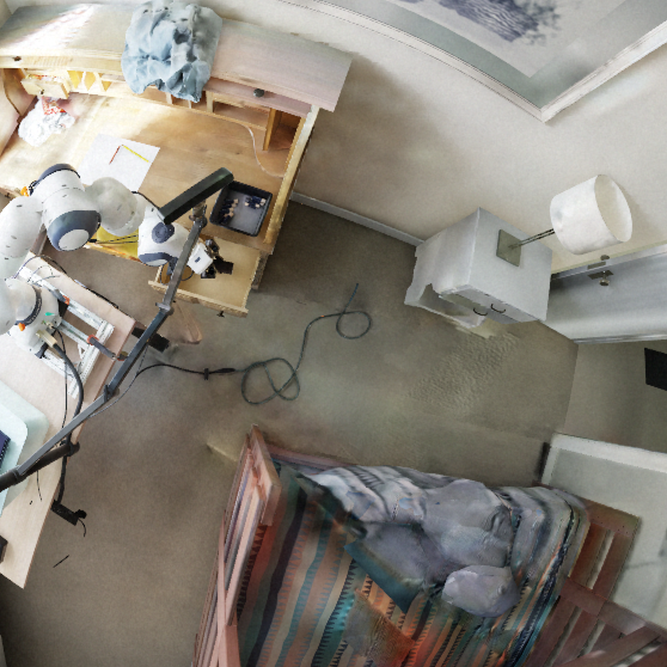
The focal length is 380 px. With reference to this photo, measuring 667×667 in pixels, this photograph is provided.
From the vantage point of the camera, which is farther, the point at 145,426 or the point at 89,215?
the point at 145,426

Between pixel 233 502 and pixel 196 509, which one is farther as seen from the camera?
pixel 196 509

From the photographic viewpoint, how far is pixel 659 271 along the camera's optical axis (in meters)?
1.260

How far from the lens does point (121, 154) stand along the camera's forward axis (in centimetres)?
111.3

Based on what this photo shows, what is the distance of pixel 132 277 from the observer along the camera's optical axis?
180.5 cm

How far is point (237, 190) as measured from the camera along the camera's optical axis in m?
1.212

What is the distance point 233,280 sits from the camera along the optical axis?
53.30 inches

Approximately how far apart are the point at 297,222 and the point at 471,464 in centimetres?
186.4

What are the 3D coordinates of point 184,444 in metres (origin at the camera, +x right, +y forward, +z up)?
(-0.784, 1.820, -0.582)

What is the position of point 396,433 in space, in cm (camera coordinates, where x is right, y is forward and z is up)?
(37.0, 213.2, -58.2)

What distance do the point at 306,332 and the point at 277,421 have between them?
0.502 m

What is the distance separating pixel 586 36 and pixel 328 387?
6.295 ft

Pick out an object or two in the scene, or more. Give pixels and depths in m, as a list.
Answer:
- bedside drawer (522, 317): 1.718 m
- blue cloth (172, 46): 0.729 m
- white paper sheet (93, 163): 1.081 m
- bedside lamp (607, 221): 1.160 m
- black tray (242, 214): 1.217 m
- white crumpled plastic bag (56, 120): 1.008 m

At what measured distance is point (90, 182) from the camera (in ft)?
3.528

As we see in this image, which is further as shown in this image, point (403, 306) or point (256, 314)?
point (403, 306)

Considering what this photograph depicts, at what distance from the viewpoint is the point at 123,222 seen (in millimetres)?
756

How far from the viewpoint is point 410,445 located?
7.060 feet

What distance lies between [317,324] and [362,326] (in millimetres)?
263
